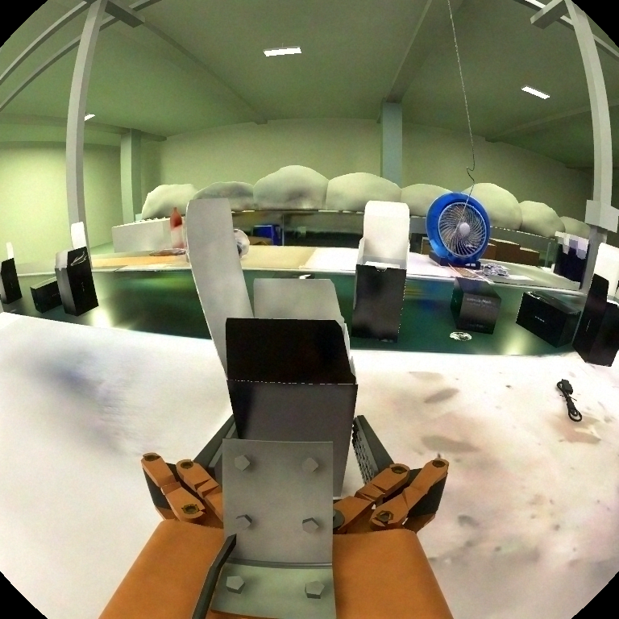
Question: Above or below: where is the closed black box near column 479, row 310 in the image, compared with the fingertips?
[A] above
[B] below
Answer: [A]

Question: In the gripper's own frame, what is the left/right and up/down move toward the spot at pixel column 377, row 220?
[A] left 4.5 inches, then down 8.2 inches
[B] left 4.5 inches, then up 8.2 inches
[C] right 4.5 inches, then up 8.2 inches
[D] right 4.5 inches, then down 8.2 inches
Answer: [C]

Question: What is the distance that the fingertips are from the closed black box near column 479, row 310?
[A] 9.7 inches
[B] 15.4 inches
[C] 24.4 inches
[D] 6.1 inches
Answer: [B]

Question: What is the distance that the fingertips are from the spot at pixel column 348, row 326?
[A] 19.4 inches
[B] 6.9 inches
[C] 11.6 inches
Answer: [C]

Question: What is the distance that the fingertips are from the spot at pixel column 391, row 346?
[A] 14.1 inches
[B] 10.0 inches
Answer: [B]

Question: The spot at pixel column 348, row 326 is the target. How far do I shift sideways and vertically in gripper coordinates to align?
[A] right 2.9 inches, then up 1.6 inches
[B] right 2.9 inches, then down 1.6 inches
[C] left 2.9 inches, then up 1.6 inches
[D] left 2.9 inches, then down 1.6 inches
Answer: [A]

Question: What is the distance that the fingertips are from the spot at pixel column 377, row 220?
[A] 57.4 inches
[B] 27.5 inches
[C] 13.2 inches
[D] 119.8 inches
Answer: [C]

